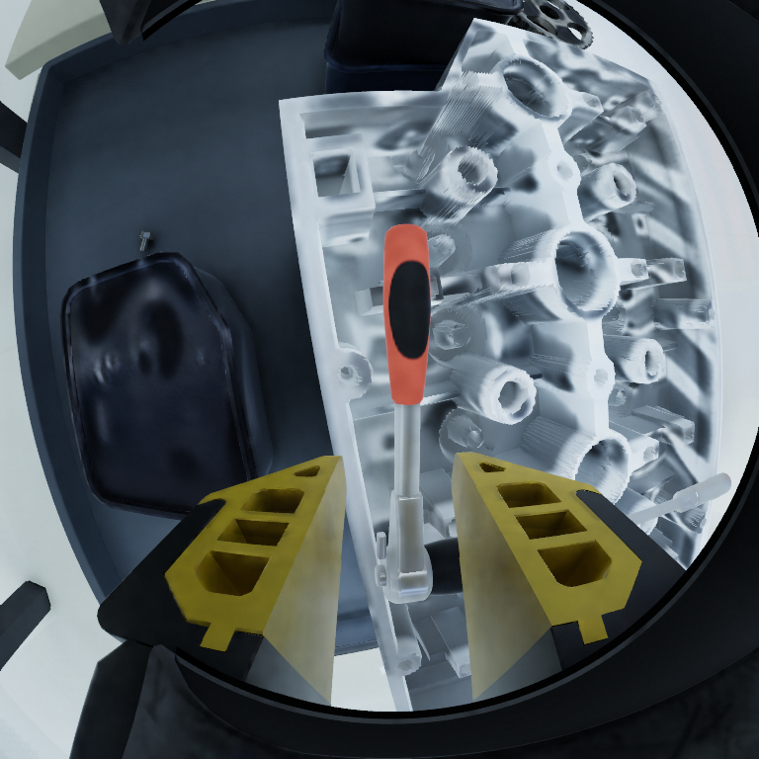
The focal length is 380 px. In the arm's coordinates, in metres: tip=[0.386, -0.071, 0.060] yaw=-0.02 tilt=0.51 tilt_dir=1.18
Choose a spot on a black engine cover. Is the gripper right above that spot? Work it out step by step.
Black engine cover: pixel (167, 380)
Going straight down, the gripper lands at: (365, 420)
Error right in the image ≈ -0.113 m
Error up in the image ≈ 0.017 m
Image right, in the arm's axes = (cos(yaw), sin(yaw)) = (cos(-0.02), sin(-0.02)) = (1.000, -0.020)
Image up, in the arm's axes = (-sin(yaw), cos(yaw)) = (0.020, 1.000)
Move = error right × image right + error up × image up = -0.113 × (1.000, -0.020) + 0.017 × (0.020, 1.000) = (-0.113, 0.019) m
Goal = tip + move = (0.386, -0.071) + (-0.113, 0.019) = (0.273, -0.052) m
Length of the move = √((-0.113)² + 0.019²) = 0.115 m
Lined up (within 0.02 m)? 0.115 ≥ 0.02, so no
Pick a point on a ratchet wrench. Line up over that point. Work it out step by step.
Ratchet wrench: pixel (406, 294)
Going straight down, the gripper lands at: (365, 420)
Error right in the image ≈ 0.006 m
Error up in the image ≈ 0.048 m
Image right, in the arm's axes = (cos(yaw), sin(yaw)) = (cos(-0.02), sin(-0.02)) = (1.000, -0.020)
Image up, in the arm's axes = (-sin(yaw), cos(yaw)) = (0.020, 1.000)
Move = error right × image right + error up × image up = 0.006 × (1.000, -0.020) + 0.048 × (0.020, 1.000) = (0.007, 0.048) m
Goal = tip + move = (0.386, -0.071) + (0.007, 0.048) = (0.393, -0.023) m
Length of the move = √(0.007² + 0.048²) = 0.049 m
Lined up already (within 0.02 m)? 0.049 ≥ 0.02, so no
